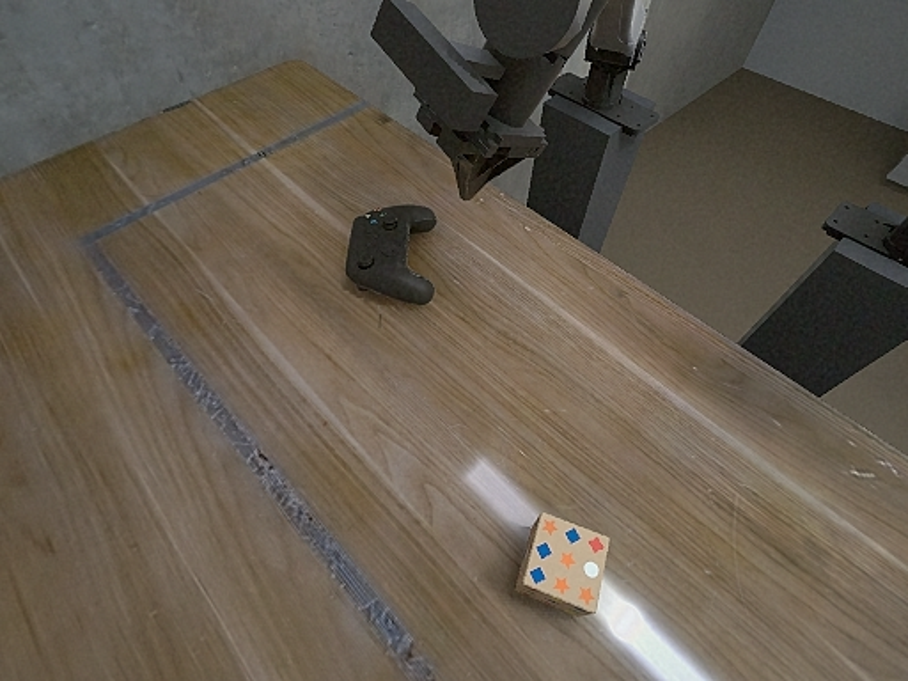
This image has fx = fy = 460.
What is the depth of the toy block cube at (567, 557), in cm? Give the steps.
Actual span ≈ 6.6 cm
Edges: (550, 604), (580, 526)
Span in pixels = √((580 − 550)² + (604 − 526)²) = 84 px
Distance from the camera = focal length × actual span / span in pixels = 460 × 6.6 / 84 = 36.1 cm
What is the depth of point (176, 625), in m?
0.379
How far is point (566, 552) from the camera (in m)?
0.357
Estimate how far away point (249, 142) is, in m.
0.739
